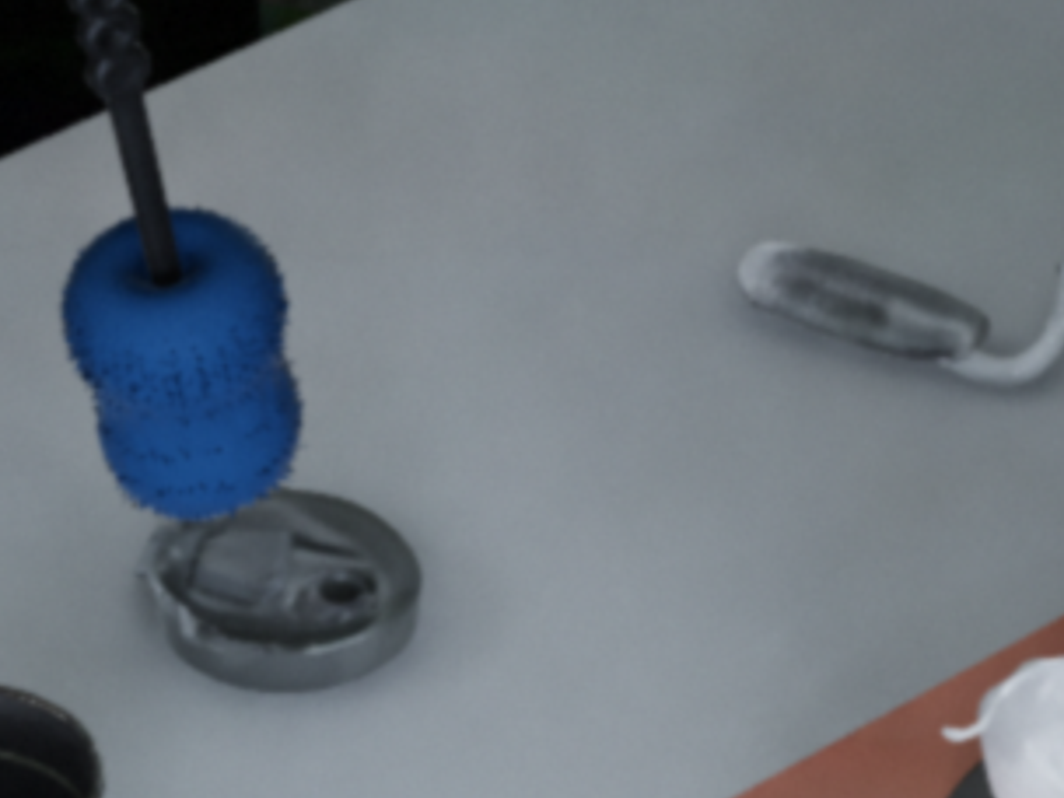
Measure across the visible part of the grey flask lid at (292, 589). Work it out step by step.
True size ≈ 8.3 cm
Edge pixels: (164, 634), (411, 549)
Size in the image = sqrt((411 - 164)^2 + (634 - 549)^2) = 261 px
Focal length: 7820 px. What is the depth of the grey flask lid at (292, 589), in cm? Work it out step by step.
Depth = focal length * true size / size in the image = 7820 * 8.3 / 261 = 248.7 cm
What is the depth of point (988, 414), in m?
2.576
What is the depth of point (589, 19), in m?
2.769
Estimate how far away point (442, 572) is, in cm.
250.0
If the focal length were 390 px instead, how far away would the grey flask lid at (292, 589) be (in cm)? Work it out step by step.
Depth = focal length * true size / size in the image = 390 * 8.3 / 261 = 12.4 cm
